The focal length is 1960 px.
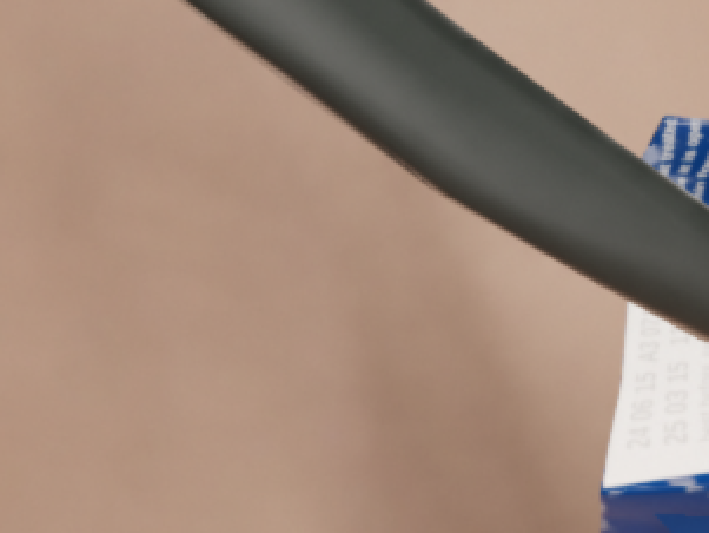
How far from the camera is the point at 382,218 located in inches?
22.33

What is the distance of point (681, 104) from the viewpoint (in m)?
0.580

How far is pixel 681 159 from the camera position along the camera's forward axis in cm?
31.9

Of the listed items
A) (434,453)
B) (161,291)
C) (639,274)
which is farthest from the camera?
(161,291)

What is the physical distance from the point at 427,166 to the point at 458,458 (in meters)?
0.410

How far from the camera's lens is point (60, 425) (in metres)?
0.539

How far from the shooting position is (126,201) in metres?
0.579

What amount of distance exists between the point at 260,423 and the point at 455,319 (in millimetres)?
62

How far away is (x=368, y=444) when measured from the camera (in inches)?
20.75

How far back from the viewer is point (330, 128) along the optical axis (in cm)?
58.7

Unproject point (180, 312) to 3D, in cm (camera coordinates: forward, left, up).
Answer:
(55.6, 4.9, -1.3)

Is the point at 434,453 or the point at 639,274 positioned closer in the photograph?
the point at 639,274

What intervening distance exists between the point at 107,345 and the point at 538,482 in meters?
0.128

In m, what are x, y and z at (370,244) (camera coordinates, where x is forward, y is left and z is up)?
(0.563, -0.005, 0.006)

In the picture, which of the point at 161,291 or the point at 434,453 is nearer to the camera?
the point at 434,453

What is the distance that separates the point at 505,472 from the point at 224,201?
0.121 meters

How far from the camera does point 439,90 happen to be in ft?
0.375

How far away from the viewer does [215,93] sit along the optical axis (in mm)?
598

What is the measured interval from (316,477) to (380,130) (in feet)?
1.356

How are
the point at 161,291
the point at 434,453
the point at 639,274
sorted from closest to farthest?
the point at 639,274
the point at 434,453
the point at 161,291

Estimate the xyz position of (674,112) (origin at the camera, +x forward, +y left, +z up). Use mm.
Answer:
(579, -95, 46)
